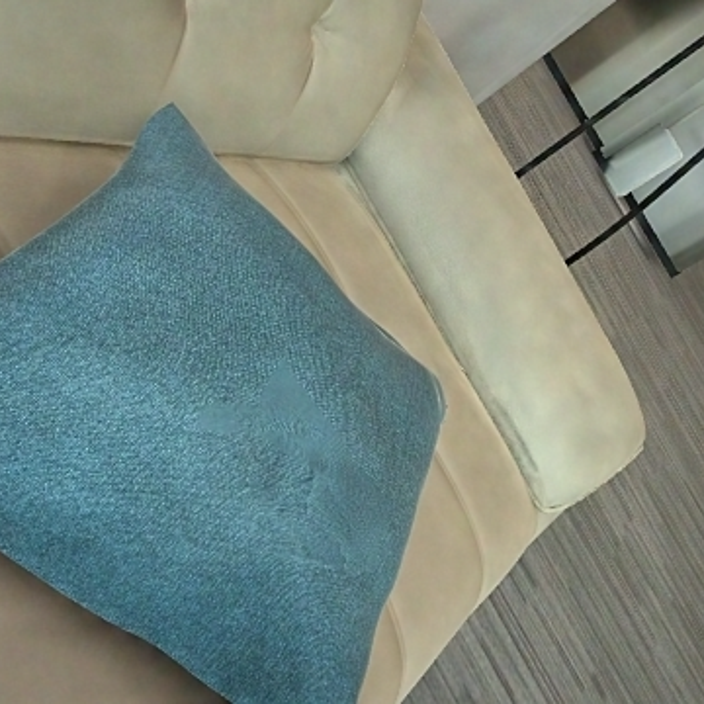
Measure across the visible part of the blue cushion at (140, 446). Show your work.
Physical size ≈ 31.3 cm
Edges: (51, 586), (284, 224)
Size in the image = √((284 − 51)² + (586 − 224)²) = 431 px
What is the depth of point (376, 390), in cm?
63.7
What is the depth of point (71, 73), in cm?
65.1
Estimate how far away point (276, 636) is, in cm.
50.9
